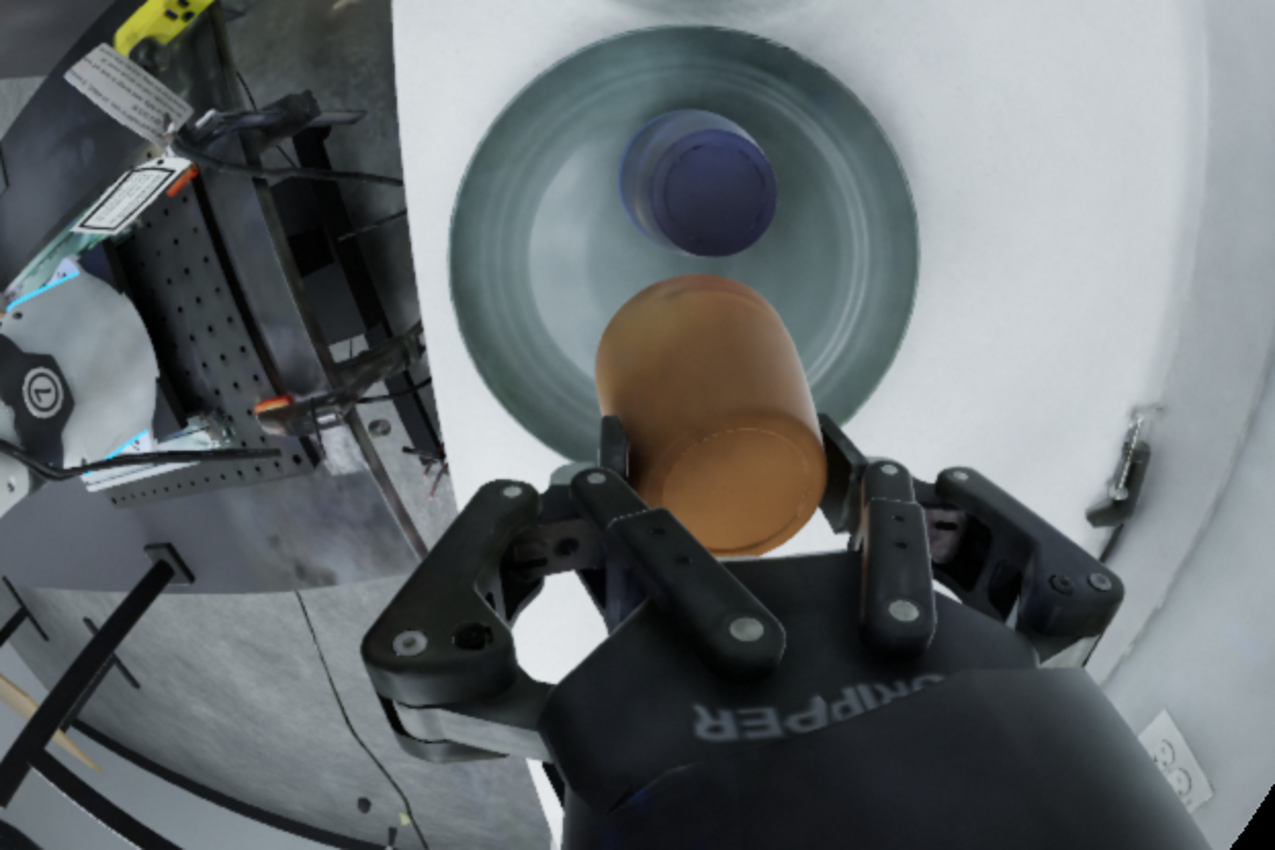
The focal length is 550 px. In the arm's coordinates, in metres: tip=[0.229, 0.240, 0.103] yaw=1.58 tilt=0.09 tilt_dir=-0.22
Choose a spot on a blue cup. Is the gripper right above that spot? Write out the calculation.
Blue cup: at (698, 168)
Where the gripper would land: (674, 306)
Offset right in the image ≈ 0.000 m
Offset up in the image ≈ 0.079 m
Image right, in the arm's axes = (cos(yaw), sin(yaw)) = (cos(1.58), sin(1.58)) = (-0.009, 1.000)
Image up, in the arm's axes = (-sin(yaw), cos(yaw)) = (-1.000, -0.009)
Move = offset right · image right + offset up · image up = 0.000 · (-0.009, 1.000) + 0.079 · (-1.000, -0.009) = (-0.079, -0.001) m
Goal = tip + move = (0.229, 0.240) + (-0.079, -0.001) = (0.150, 0.239) m
Distance to move = √((-0.079)² + (-0.001)²) = 0.079 m
Lined up (within 0.02 m)? 0.079 ≥ 0.02, so no
